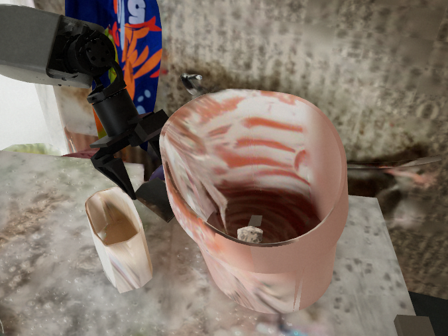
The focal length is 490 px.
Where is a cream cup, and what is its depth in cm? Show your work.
Pixel: (124, 232)
Edges: (105, 188), (133, 289)
Apparent size = sqrt((133 - 105)^2 + (289 - 188)^2) = 105 px
Actual size ≈ 13.8 cm
Depth = focal length * actual size / apparent size = 490 * 13.8 / 105 = 64.4 cm
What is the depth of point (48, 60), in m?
0.690
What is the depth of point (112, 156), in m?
0.723
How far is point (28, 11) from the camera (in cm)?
69.6
